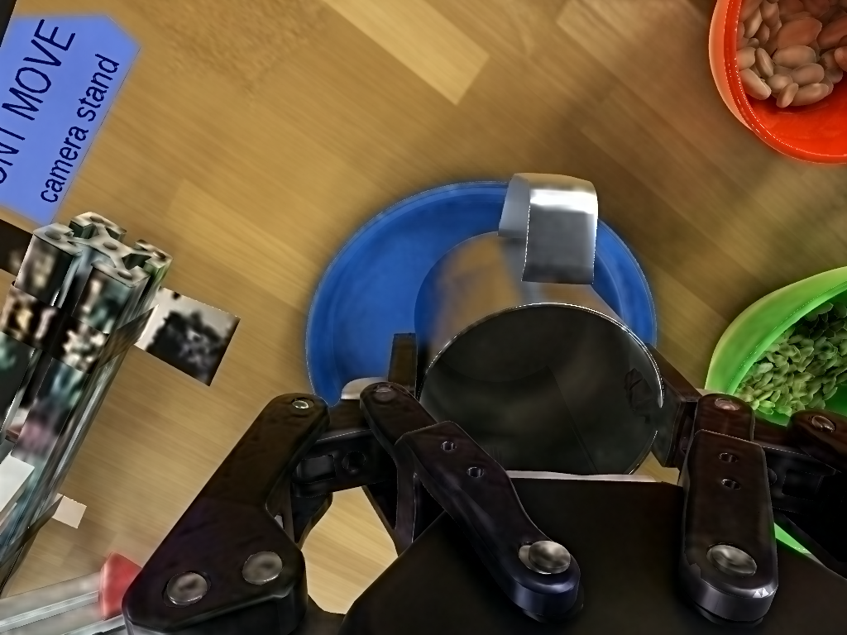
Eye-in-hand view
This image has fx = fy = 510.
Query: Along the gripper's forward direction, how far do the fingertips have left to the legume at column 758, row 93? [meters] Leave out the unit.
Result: 0.091
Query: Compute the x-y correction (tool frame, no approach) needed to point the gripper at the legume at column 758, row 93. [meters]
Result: right by 0.114 and up by 0.085
